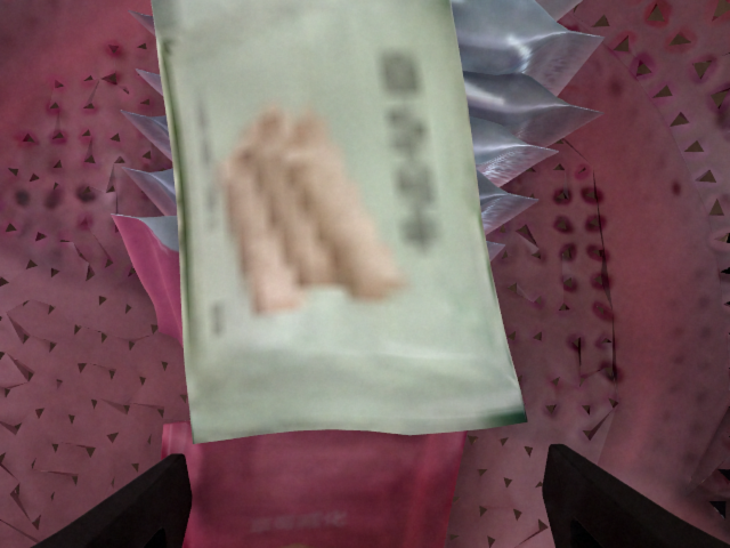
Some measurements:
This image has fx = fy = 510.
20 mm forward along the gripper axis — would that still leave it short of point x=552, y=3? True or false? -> true
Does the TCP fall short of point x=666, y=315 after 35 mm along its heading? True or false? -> true
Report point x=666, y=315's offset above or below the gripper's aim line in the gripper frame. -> 14 mm up
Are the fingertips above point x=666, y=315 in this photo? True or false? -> false
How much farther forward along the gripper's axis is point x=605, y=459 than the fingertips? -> 26 mm
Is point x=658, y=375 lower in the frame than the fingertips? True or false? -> false
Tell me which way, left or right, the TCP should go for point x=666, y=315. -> right
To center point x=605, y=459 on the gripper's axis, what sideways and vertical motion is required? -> 68 mm right; 21 mm down
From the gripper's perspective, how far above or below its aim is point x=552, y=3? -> 95 mm up
